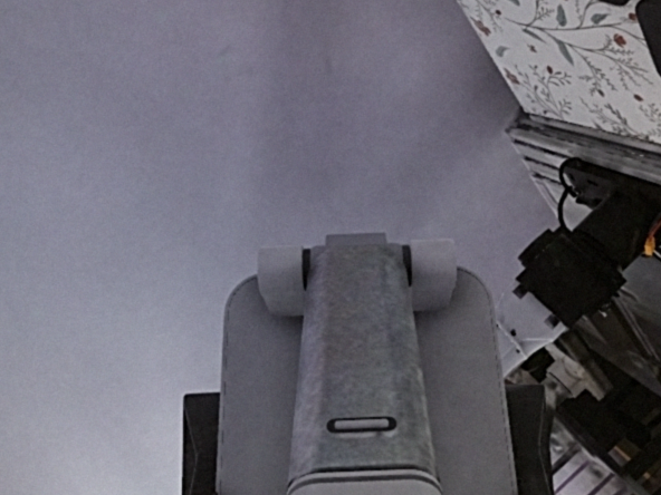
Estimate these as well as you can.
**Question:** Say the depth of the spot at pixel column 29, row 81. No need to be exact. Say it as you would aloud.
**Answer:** sixty-one centimetres

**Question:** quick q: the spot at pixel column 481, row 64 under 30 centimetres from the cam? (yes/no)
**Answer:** no

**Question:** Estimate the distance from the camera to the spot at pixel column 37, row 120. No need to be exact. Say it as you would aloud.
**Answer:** sixty-three centimetres

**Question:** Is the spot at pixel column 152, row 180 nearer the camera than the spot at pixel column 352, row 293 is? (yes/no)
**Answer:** no

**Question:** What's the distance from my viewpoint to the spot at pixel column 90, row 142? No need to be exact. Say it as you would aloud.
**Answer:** sixty-five centimetres

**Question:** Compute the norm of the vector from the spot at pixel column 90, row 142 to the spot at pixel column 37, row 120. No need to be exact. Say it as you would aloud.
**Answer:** five centimetres

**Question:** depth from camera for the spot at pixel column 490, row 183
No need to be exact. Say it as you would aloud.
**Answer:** eighty-one centimetres

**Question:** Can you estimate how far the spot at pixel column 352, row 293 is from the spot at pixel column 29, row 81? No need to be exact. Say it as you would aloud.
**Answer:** fifty-nine centimetres

